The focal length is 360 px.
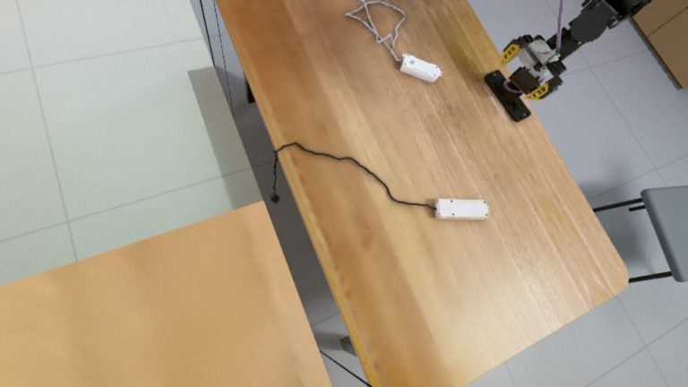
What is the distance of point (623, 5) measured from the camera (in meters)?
0.697

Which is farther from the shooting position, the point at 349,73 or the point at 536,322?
the point at 349,73

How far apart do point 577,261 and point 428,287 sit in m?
0.504

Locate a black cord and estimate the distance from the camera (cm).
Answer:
[273,199], 144.3 cm

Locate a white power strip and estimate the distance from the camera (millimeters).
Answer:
(465,209), 1043 millimeters

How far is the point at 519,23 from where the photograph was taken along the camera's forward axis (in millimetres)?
2473

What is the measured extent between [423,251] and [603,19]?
0.651 meters

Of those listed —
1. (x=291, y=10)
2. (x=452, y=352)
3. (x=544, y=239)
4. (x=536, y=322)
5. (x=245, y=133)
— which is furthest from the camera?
(x=245, y=133)

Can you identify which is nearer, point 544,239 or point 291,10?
point 544,239

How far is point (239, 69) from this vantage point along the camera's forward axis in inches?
75.66

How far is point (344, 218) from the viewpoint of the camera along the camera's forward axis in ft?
3.259

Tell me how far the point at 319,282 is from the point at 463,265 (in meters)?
0.808

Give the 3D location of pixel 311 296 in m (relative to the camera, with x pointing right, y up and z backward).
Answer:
(-0.149, -0.472, -1.628)

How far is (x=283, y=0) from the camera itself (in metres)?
1.189

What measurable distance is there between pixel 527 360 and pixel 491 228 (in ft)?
3.496

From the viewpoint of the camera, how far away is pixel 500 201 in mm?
1113

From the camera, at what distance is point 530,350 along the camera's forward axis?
69.12 inches

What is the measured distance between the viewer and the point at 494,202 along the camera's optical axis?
3.632 ft

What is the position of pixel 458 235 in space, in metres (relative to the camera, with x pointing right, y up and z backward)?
(0.335, -0.122, -1.047)
